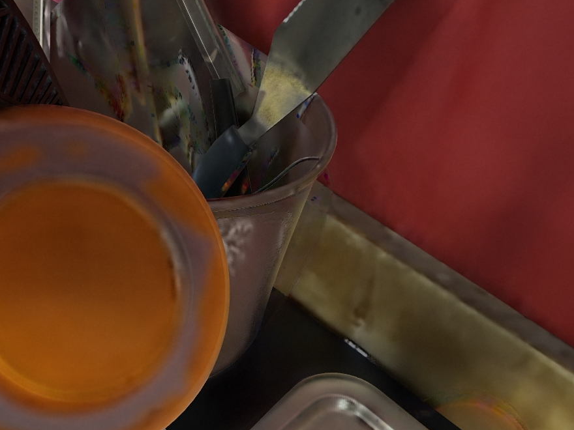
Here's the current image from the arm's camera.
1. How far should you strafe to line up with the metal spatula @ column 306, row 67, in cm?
For the metal spatula @ column 306, row 67: 5.4 cm to the right.
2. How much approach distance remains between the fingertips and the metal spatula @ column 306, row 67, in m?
Estimated 0.160 m.
